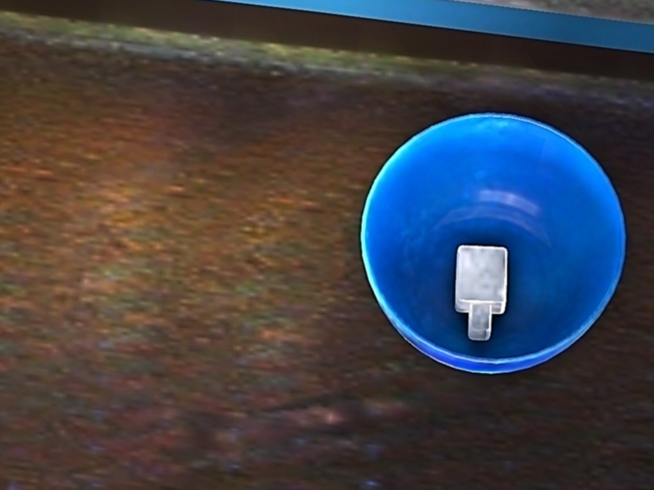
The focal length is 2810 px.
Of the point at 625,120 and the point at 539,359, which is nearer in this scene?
the point at 539,359

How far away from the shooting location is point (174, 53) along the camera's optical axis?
1012mm

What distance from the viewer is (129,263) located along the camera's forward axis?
3.234 feet

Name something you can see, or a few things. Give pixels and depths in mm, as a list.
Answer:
- small white block (478,274): 969 mm
- blue bowl (522,186): 980 mm

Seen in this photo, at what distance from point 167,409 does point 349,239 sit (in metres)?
0.089

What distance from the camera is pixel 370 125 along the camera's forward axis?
39.48 inches

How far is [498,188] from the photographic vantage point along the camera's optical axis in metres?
0.983

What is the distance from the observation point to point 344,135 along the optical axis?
1.001 m

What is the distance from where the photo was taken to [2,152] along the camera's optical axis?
39.34 inches

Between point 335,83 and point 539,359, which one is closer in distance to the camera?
point 539,359

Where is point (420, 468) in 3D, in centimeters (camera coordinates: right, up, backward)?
(3.2, -7.7, -96.2)

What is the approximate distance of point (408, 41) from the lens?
1013 millimetres

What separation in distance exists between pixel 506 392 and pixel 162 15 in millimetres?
186

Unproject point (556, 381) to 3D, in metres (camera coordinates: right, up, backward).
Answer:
(0.079, -0.047, -0.972)

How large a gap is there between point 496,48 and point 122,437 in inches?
7.69

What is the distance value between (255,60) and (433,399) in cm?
14.1

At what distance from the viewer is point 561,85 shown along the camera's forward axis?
1.008 metres
